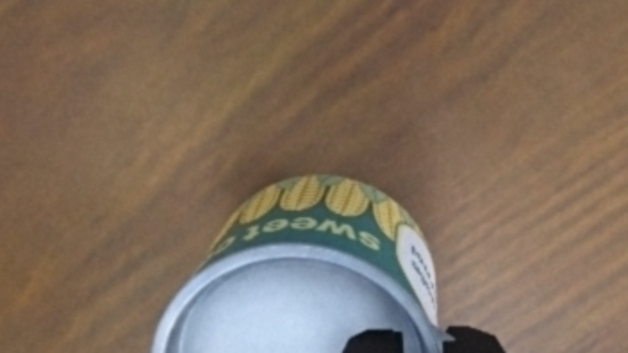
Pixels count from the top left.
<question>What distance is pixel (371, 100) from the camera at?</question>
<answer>About 25 centimeters.</answer>
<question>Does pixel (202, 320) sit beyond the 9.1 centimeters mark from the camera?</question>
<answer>yes</answer>
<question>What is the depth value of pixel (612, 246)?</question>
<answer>Looks like 25 centimeters.</answer>
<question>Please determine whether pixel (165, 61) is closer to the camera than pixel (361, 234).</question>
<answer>no</answer>
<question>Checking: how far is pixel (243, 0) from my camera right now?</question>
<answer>24 centimeters, roughly.</answer>
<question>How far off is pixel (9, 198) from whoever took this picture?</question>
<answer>About 27 centimeters from the camera.</answer>
